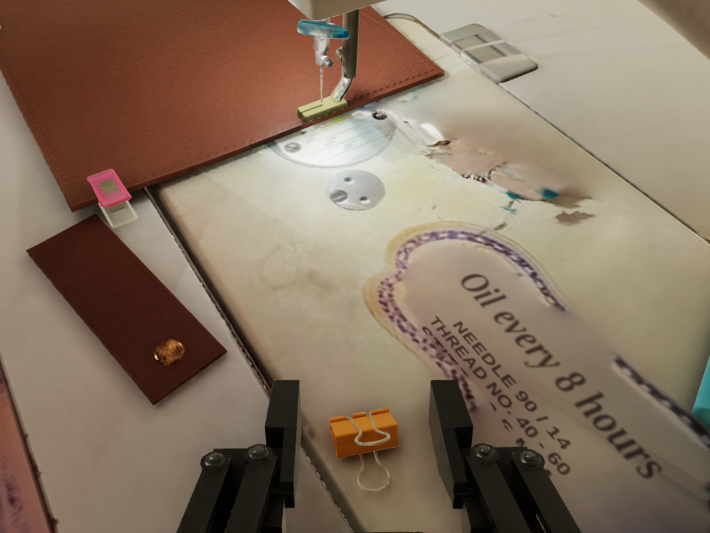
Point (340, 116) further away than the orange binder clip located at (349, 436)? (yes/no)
yes
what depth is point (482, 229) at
0.265 metres
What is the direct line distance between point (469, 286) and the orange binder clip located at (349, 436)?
0.080 metres
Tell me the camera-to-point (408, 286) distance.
0.245 metres
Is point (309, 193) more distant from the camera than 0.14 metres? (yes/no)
yes
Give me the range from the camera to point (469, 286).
0.246 metres
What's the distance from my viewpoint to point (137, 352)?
0.221 metres
